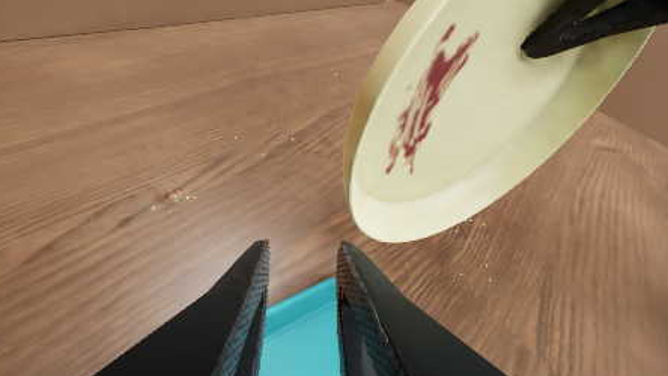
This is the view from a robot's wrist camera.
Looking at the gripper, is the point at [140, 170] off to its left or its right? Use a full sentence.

Measured against the claw, the point at [140, 170] lies left.

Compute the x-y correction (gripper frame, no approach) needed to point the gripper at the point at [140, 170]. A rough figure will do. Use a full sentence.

To line the gripper up with the point at [140, 170] in its own frame, it should move 14 cm to the left and 6 cm down.

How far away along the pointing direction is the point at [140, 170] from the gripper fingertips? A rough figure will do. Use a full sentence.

Counting only the direction the gripper points, the point at [140, 170] is ahead of the jaw tips by 16 cm.

